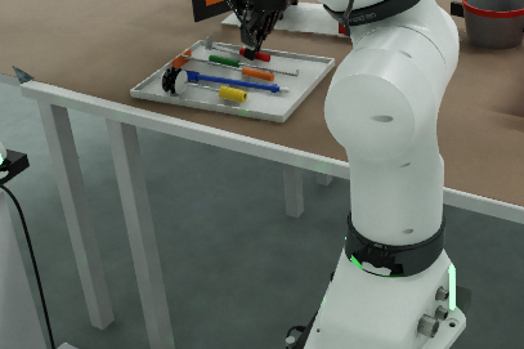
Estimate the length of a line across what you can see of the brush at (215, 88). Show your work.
Physical span ~ 15.7 cm
Edges: (160, 78), (247, 95)
Span in the image = sqrt((247 - 160)**2 + (95 - 78)**2) = 89 px
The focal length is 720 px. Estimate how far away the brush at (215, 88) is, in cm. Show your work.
Depth = focal length * physical span / span in the image = 720 * 15.7 / 89 = 127.0 cm
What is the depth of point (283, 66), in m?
1.36
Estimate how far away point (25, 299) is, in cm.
138.5
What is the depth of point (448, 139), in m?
1.12
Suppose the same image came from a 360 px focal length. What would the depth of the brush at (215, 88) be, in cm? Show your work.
Depth = focal length * physical span / span in the image = 360 * 15.7 / 89 = 63.5 cm
